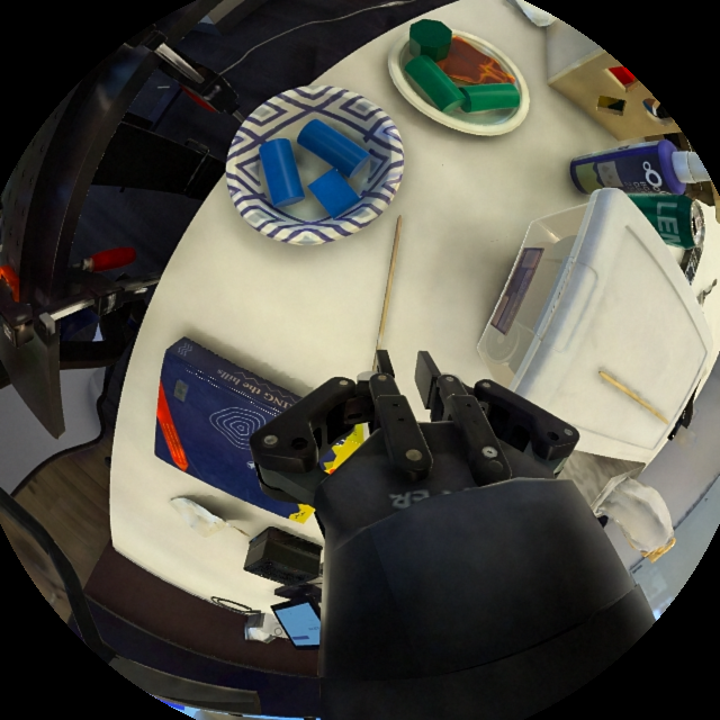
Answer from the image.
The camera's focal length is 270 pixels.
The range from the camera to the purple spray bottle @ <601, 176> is 15.1 centimetres.
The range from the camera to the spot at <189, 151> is 23.4 centimetres.
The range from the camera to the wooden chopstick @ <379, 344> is 27.6 centimetres.
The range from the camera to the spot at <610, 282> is 12.6 centimetres.
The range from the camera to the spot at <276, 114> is 16.0 centimetres.
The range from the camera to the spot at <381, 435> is 9.4 centimetres.
